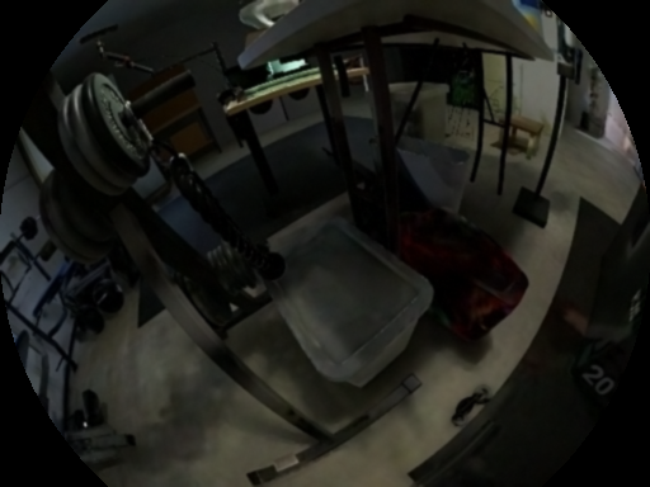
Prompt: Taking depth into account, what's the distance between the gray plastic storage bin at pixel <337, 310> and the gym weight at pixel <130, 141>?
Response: Around 44.0 cm

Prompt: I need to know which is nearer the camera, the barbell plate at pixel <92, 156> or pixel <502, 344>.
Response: The barbell plate at pixel <92, 156>

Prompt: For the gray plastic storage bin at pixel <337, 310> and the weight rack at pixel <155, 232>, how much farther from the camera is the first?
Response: Around 12.7 cm

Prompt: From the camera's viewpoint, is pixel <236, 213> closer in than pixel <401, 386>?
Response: No

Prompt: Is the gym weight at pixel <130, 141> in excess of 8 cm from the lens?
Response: Yes

